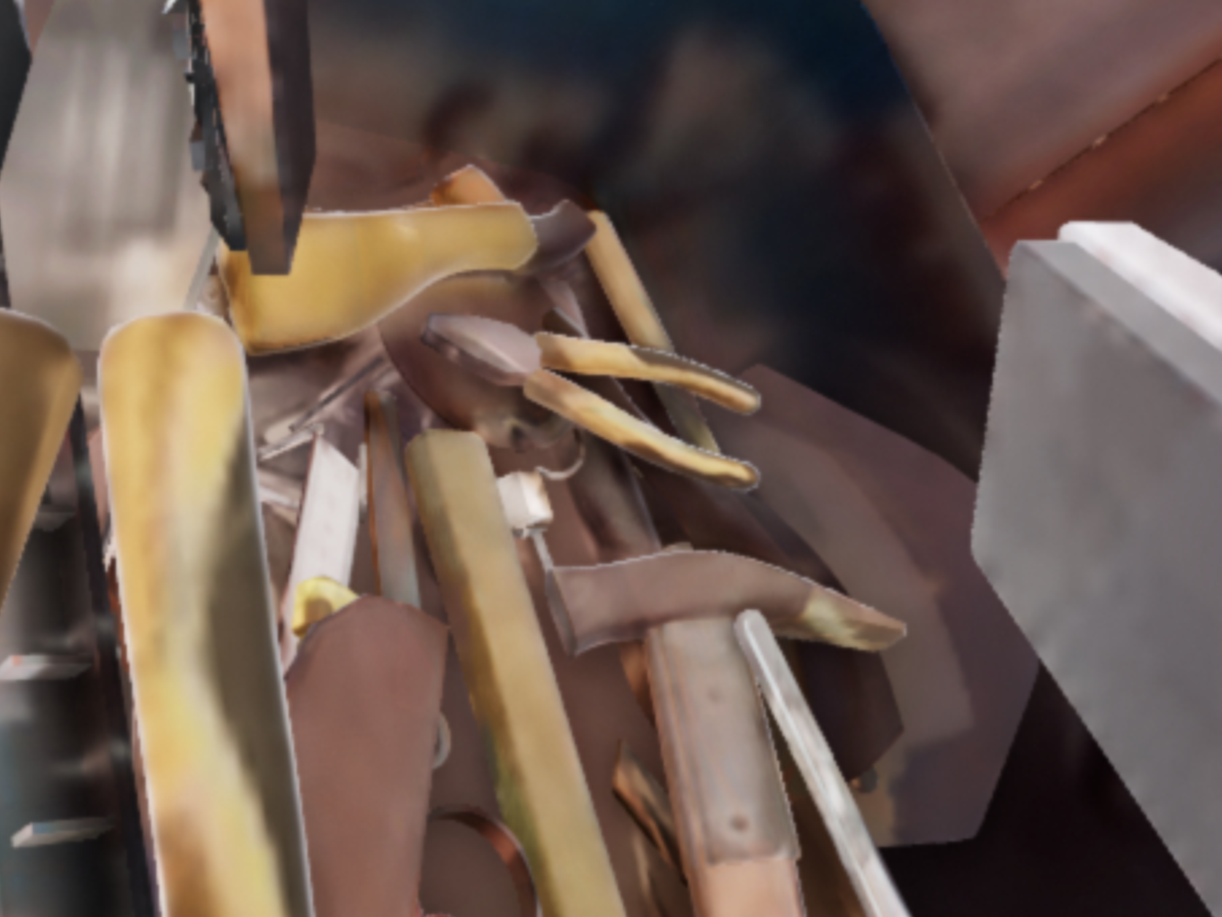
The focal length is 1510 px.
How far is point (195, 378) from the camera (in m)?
0.14
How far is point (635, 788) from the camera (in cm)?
47.0
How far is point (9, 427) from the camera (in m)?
0.14
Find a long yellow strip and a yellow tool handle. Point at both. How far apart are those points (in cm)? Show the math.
Long yellow strip: pixel (557, 823), depth ≈ 43.1 cm
Yellow tool handle: pixel (370, 281), depth ≈ 48.8 cm
Gap across the image ≈ 16.4 cm
Depth gap = 48.8 - 43.1 = 5.7 cm
Total distance = √(gap across the image² + depth gap²) = √(16.4² + 5.7²) = 17.4 cm
